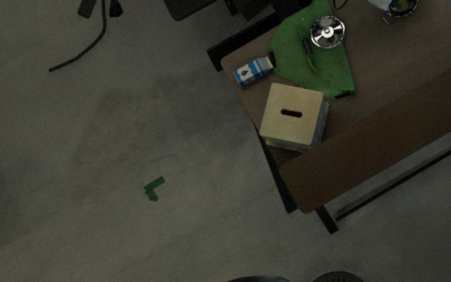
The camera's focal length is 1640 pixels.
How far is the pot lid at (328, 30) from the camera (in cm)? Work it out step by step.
True size ~ 9.9 cm
Opposite edges: (315, 44), (339, 19)
Size in the image = sqrt((339 - 315)**2 + (44 - 19)**2) = 35 px
Distance from the camera = focal length * true size / size in the image = 1640 * 9.9 / 35 = 463.9 cm
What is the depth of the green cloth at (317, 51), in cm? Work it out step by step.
True size ~ 20.5 cm
Opposite edges: (272, 66), (343, 44)
Size in the image = sqrt((343 - 272)**2 + (66 - 44)**2) = 74 px
Distance from the camera = focal length * true size / size in the image = 1640 * 20.5 / 74 = 454.3 cm
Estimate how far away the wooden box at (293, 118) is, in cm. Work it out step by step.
True size ~ 18.0 cm
Opposite edges: (286, 149), (302, 86)
Size in the image = sqrt((302 - 286)**2 + (149 - 86)**2) = 65 px
Distance from the camera = focal length * true size / size in the image = 1640 * 18.0 / 65 = 454.2 cm
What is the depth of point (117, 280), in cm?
528.5
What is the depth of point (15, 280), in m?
5.36
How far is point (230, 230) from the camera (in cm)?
524.5
